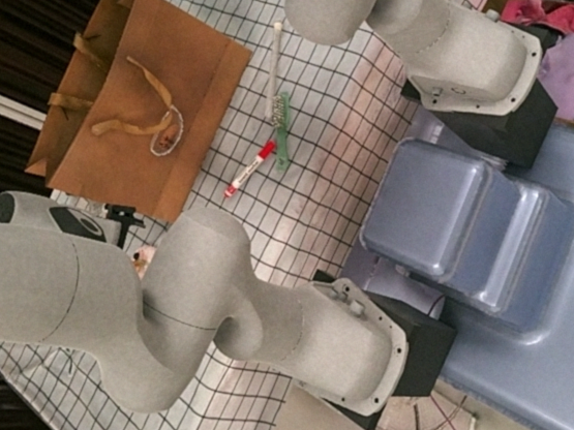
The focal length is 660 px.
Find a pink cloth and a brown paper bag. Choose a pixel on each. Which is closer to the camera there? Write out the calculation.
Pink cloth: pixel (571, 19), depth: about 145.4 cm
Brown paper bag: pixel (129, 27), depth: about 116.8 cm
Depths: 116.8 < 145.4
Closer to the camera: brown paper bag
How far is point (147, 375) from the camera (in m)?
0.734
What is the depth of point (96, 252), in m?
0.662
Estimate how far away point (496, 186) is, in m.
1.054
